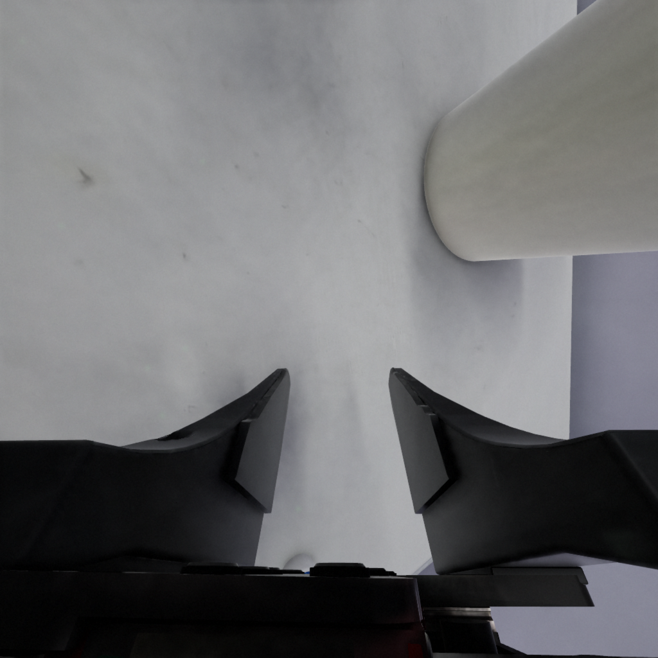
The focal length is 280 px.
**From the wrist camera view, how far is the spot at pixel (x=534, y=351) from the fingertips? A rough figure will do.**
41 centimetres

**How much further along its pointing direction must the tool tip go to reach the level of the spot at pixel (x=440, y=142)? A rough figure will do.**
22 centimetres

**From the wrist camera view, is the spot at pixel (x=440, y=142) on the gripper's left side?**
no

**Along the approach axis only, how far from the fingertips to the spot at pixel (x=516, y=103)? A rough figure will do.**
17 centimetres

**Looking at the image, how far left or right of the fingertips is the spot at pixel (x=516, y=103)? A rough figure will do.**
right 13 centimetres

